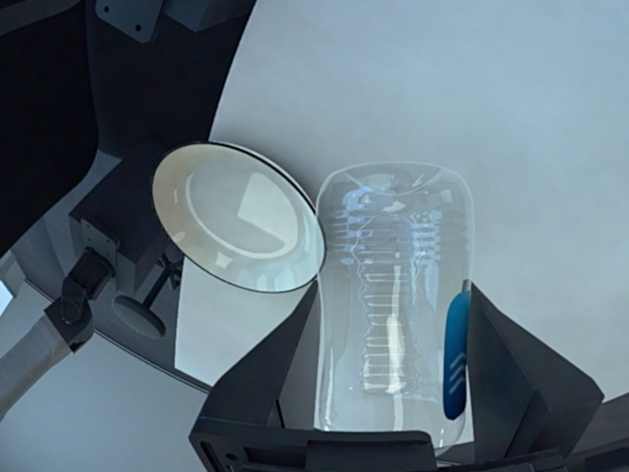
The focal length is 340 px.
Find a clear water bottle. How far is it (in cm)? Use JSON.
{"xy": [398, 226], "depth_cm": 10.5}
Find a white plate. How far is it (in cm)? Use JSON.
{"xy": [229, 238], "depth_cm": 34.1}
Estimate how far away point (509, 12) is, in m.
0.16
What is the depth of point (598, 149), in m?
0.21
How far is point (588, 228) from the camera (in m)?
0.26
